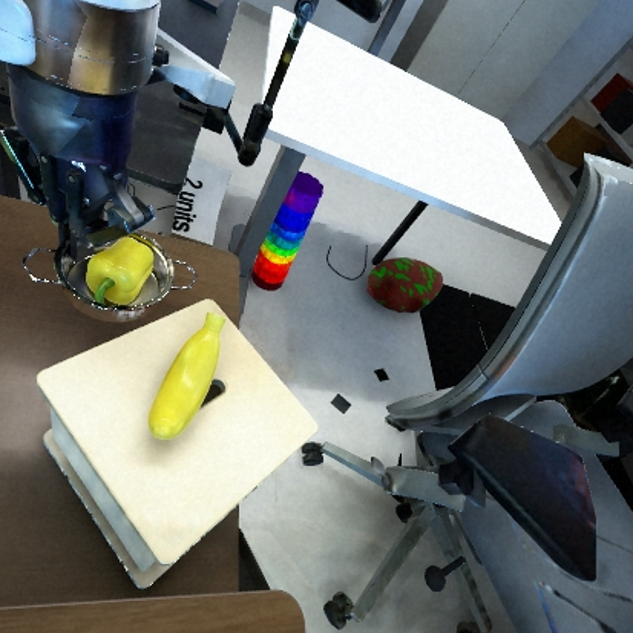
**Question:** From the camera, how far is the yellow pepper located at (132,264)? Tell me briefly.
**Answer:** Close to 35.6 centimetres.

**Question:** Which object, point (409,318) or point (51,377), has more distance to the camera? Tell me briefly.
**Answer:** point (409,318)

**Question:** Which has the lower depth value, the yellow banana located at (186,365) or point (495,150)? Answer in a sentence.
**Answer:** Pretty sure it's the yellow banana located at (186,365).

